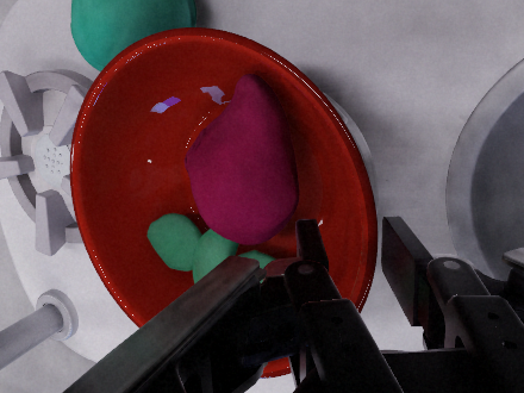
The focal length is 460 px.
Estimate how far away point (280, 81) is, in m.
0.20
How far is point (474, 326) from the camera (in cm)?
9.1
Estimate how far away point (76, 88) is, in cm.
29.4
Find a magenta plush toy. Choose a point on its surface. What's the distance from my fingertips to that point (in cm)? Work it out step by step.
Where the fingertips would meet: pixel (347, 242), depth: about 17.0 cm
Magenta plush toy: pixel (245, 133), depth: about 19.6 cm
Ahead = object depth - fingertip depth = 19.6 - 17.0 = 2.6 cm
Right of the fingertips: about -3.9 cm
Down from the fingertips: about -4.1 cm
Total distance = sqrt(ahead^2 + right^2 + down^2) = sqrt(2.6^2 + (-3.9)^2 + (-4.1)^2) = 6.2 cm
